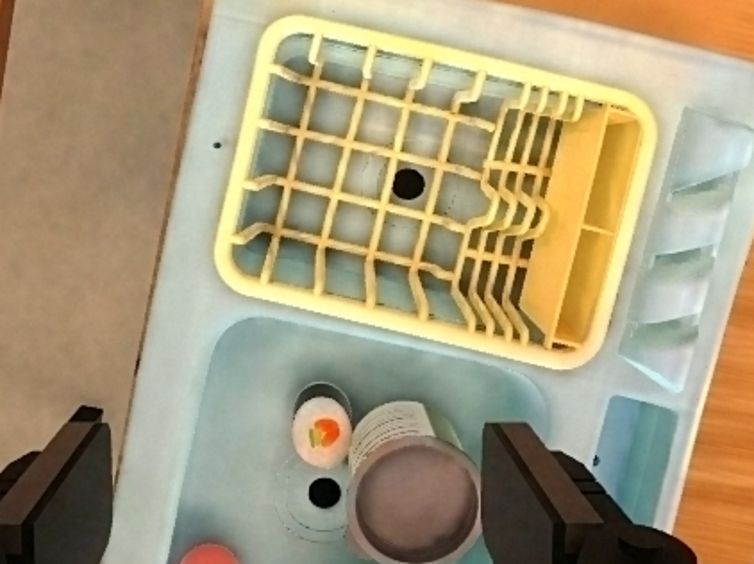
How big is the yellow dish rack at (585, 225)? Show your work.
Actual span ≈ 18.4 cm
Edges: (237, 144), (632, 239)
Span in pixels = sqrt((632 - 237)^2 + (239 - 144)^2) = 406 px
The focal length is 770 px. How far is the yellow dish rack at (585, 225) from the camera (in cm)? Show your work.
Depth = focal length * actual span / span in pixels = 770 * 18.4 / 406 = 34.9 cm
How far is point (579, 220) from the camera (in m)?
0.35
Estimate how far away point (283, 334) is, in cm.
41.8
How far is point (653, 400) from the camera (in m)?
0.36
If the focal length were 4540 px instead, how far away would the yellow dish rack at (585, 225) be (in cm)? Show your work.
Depth = focal length * actual span / span in pixels = 4540 * 18.4 / 406 = 205.8 cm
